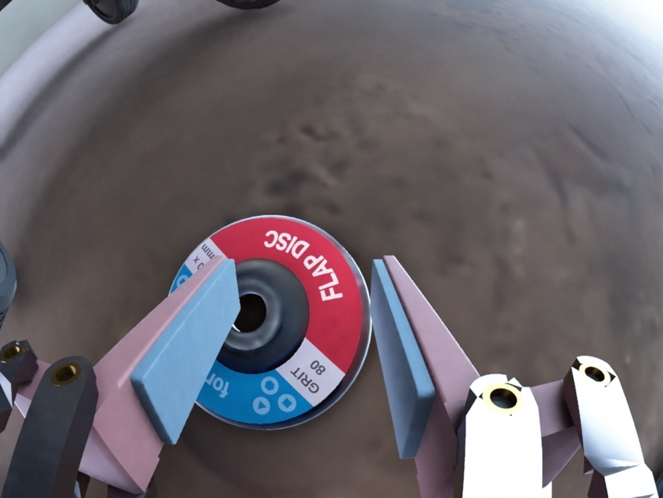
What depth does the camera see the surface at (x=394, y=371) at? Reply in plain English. In this image, the depth of the surface at (x=394, y=371) is roughly 5.9 cm.
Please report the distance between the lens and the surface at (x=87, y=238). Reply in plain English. Seen from the camera, the surface at (x=87, y=238) lies at a depth of 15.9 cm.
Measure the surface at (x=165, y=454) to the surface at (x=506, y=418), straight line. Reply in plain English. Between the surface at (x=165, y=454) and the surface at (x=506, y=418), the distance is 14.4 cm.
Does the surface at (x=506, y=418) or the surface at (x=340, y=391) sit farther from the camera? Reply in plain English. Measured from the camera, the farther of the surface at (x=506, y=418) and the surface at (x=340, y=391) is the surface at (x=340, y=391).
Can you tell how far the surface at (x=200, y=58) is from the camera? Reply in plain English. The surface at (x=200, y=58) sits 22.3 cm from the camera.
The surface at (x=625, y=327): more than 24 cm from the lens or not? no
